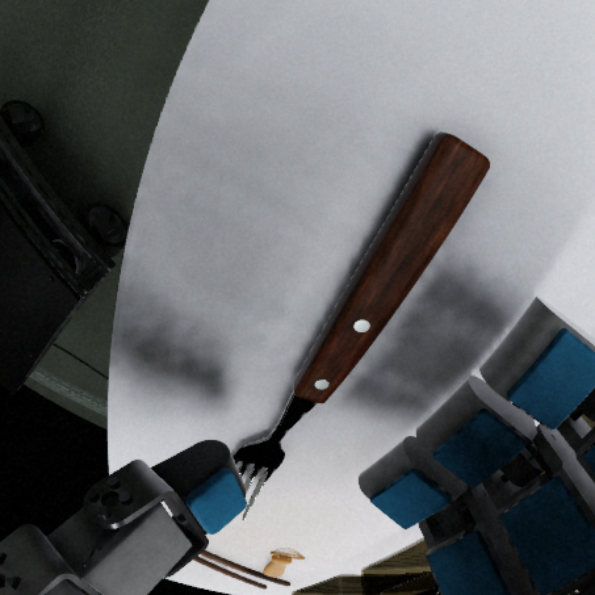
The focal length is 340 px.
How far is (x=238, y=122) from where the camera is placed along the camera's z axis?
7.9 centimetres

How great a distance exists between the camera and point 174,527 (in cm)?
8.4

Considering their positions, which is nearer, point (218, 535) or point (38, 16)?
point (218, 535)

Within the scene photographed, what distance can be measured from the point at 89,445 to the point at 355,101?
1.58 m

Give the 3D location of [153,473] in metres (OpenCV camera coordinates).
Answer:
(-0.044, 0.054, 0.088)

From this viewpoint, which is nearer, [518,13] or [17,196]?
[518,13]

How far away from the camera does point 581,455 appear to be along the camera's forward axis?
6.1 cm

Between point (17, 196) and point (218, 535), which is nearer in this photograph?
point (218, 535)

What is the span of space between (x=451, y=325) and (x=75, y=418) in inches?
63.93

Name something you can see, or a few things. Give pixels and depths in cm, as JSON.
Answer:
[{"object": "fork", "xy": [451, 187], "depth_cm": 7.6}]

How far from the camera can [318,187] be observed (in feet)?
0.29

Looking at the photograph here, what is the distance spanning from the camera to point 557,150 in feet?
0.25

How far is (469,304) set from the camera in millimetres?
105

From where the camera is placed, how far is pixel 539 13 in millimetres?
54

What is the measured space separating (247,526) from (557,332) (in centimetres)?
23.6

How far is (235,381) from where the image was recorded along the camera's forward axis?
0.13 metres

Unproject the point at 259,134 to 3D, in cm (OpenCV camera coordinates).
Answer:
(-1.0, -4.2, 8.1)

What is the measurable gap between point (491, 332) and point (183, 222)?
0.11 m
